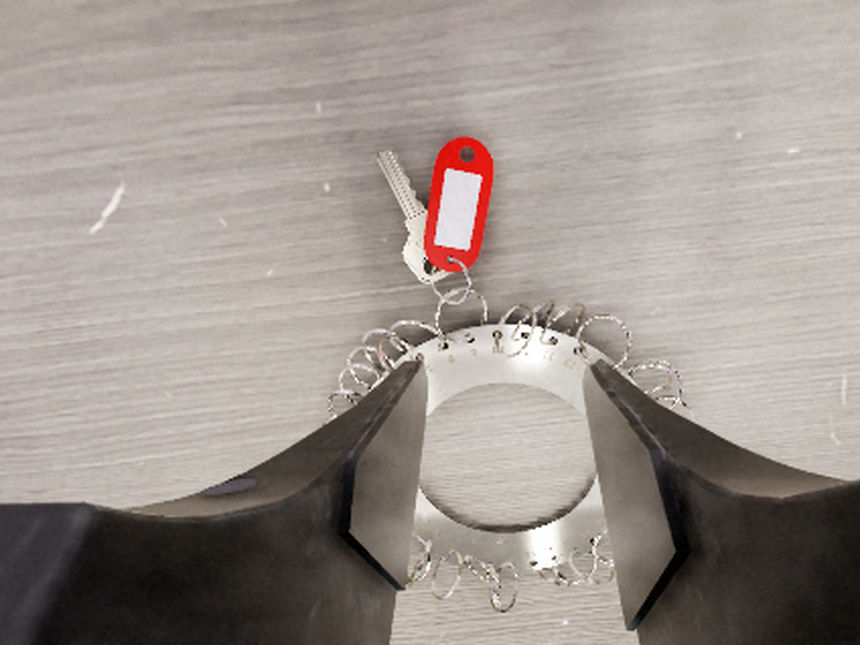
Which of the two, the silver keyring at <493, 364> or point <29, 82>, is closer to the fingers of the gripper? -> the silver keyring at <493, 364>
How far are the pincers' tips from point <230, 43>? -> 14.3 centimeters
